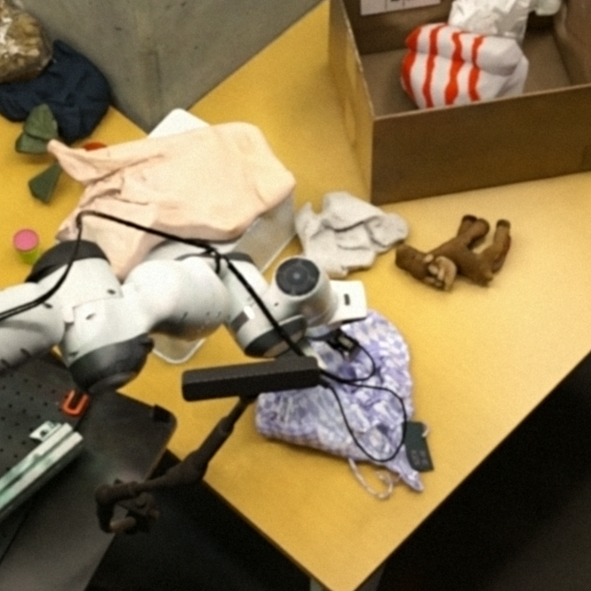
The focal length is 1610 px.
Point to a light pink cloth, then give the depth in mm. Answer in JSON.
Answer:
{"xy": [225, 176], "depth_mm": 2805}

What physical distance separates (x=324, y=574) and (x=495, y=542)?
3.062ft

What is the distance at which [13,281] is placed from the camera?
295.0cm

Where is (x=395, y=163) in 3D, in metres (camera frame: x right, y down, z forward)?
(0.181, -0.239, 2.945)

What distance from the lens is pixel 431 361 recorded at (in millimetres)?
2871

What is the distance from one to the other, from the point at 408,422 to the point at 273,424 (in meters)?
0.23

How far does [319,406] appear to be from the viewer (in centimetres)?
274.1

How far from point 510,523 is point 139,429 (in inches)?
47.39

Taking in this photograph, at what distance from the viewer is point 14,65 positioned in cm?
312.0

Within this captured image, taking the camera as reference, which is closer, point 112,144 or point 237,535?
point 112,144

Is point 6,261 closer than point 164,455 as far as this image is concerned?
Yes

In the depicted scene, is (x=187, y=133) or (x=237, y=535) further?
(x=237, y=535)

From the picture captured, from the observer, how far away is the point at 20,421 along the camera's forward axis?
2594 mm

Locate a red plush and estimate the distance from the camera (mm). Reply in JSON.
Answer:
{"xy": [42, 127], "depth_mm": 3035}

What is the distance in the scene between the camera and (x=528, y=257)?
2.99 m

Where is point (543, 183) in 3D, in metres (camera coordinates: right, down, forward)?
(0.475, -0.215, 3.086)

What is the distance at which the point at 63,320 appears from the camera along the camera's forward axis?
7.030 ft

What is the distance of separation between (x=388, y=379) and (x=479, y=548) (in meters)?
0.85

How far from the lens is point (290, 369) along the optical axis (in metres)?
2.01
